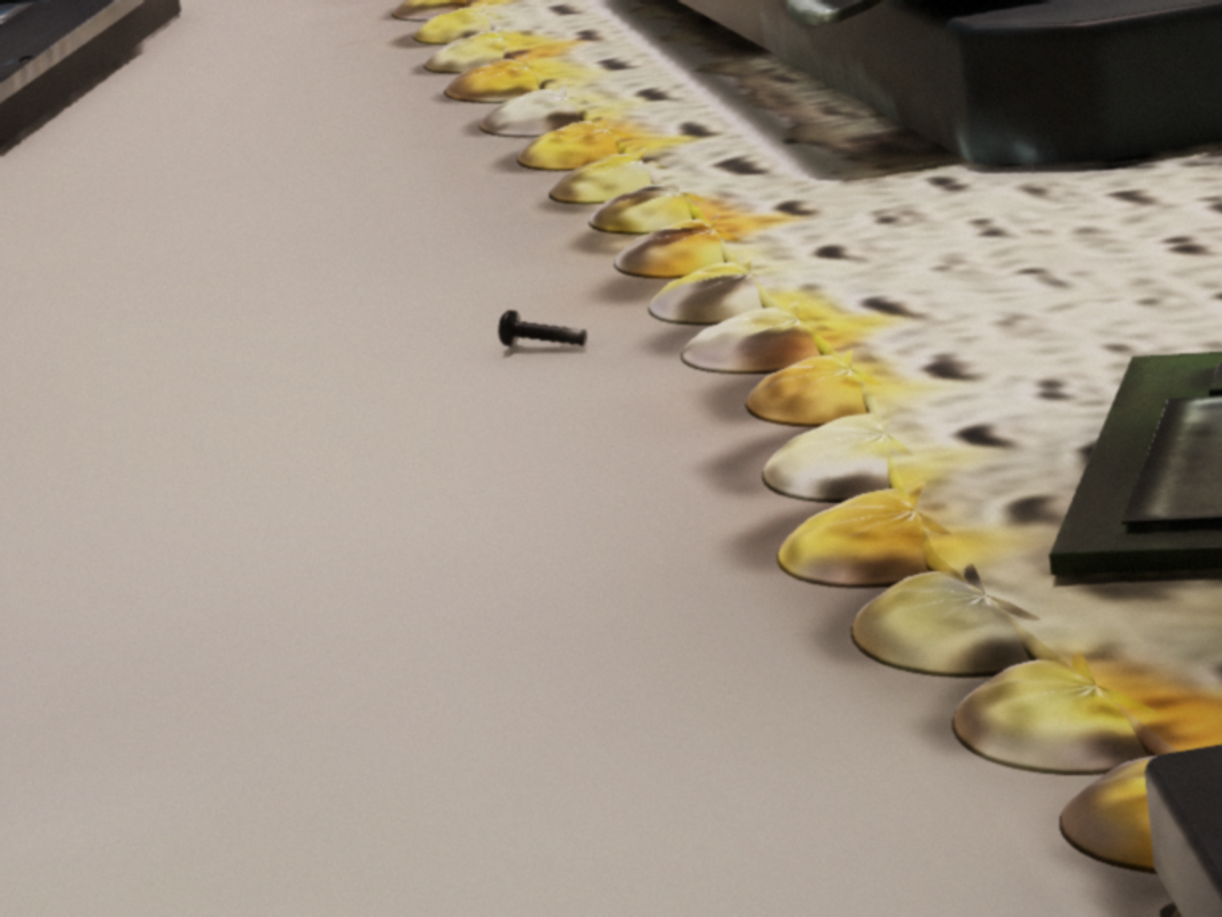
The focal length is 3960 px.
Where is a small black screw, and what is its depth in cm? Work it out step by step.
Position in the image: (548, 333)
Edge pixels: (498, 328), (577, 328)
Apparent size = 577 - 498 = 79 px
Physical size ≈ 1.1 cm
Depth = focal length * physical size / apparent size = 3960 * 1.1 / 79 = 55.1 cm
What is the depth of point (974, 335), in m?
0.495
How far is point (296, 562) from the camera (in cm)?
44.9
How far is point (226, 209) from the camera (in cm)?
62.3
